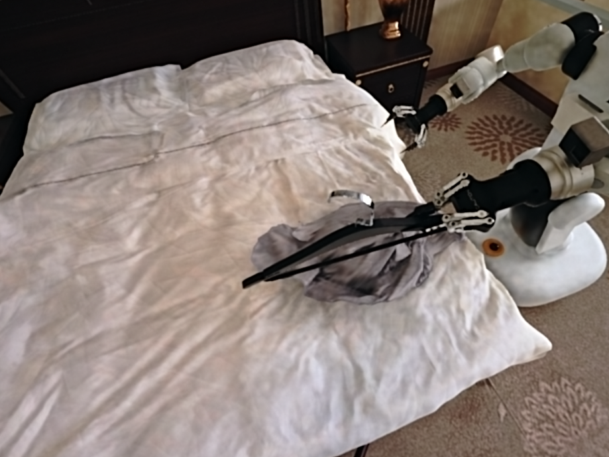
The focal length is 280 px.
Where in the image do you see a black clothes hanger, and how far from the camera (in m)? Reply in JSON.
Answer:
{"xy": [372, 228], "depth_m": 0.374}

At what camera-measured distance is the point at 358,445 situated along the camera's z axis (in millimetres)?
725

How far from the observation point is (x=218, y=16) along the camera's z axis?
1.634m

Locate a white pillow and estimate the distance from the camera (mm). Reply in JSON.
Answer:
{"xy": [87, 113], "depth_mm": 1595}

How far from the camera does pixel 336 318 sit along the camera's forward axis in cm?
88.1

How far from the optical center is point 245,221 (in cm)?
109.7

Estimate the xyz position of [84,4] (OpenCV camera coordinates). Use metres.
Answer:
(-1.101, -1.142, 1.463)

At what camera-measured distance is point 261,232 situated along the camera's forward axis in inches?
41.45

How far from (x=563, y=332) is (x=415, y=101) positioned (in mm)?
1647

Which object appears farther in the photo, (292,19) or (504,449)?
(292,19)

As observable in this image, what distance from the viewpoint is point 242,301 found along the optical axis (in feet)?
3.048

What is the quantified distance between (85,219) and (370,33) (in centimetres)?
200.1

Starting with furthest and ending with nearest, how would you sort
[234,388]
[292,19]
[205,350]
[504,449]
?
[292,19], [504,449], [205,350], [234,388]

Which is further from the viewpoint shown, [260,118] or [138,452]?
[260,118]

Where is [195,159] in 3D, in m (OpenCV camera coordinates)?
(-0.474, -0.313, 1.270)

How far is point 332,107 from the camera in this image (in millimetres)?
1342

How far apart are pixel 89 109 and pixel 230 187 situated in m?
1.051

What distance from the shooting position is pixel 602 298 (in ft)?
4.157

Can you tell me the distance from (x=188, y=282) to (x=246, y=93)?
1031 mm
